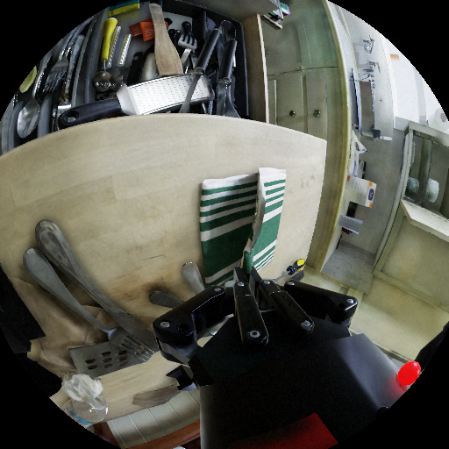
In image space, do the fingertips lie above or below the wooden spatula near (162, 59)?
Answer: below
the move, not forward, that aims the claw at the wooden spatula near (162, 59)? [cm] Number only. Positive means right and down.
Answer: [-12, -31]
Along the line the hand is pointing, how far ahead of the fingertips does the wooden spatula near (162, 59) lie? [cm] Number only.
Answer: 6
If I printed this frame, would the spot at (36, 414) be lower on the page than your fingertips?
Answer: yes
